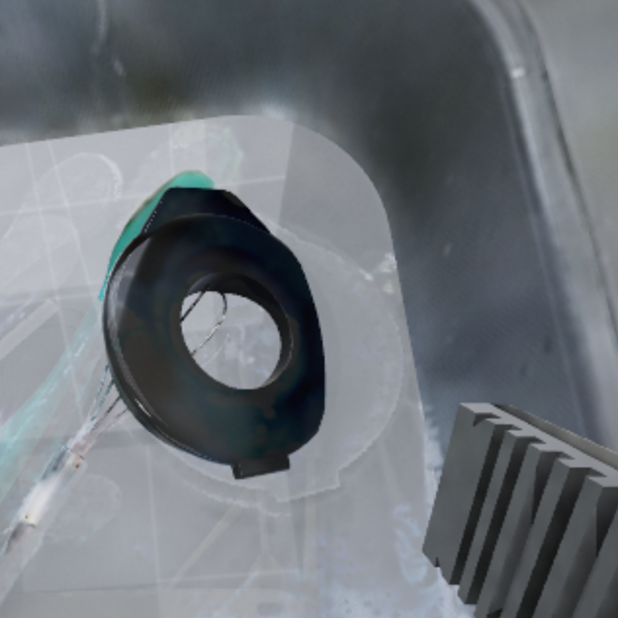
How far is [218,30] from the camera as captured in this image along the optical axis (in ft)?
0.855

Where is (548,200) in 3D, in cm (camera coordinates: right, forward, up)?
(6.7, 20.6, 2.7)

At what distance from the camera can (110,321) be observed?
0.194m

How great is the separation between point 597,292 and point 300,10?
169 millimetres

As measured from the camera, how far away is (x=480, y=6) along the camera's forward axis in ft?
0.770

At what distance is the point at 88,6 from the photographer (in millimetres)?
230

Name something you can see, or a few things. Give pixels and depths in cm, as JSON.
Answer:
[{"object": "metal whisk", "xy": [53, 472], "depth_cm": 19.5}, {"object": "black blender lid", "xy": [235, 425], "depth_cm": 20.7}]

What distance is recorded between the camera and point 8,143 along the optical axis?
264 millimetres

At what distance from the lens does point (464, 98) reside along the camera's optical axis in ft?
0.796

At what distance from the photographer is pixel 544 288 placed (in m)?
0.198

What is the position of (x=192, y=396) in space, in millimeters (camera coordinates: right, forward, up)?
(-51, 199, -37)

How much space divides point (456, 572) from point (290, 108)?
268 millimetres

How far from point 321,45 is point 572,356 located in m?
0.175

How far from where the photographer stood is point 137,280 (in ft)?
0.682
